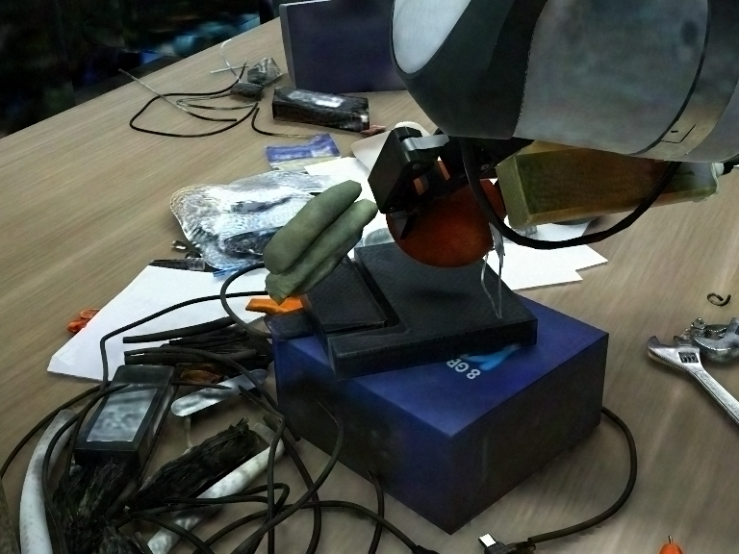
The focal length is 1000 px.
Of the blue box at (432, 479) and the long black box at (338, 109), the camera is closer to the blue box.
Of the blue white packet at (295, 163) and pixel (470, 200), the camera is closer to pixel (470, 200).
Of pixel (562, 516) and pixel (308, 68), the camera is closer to pixel (562, 516).
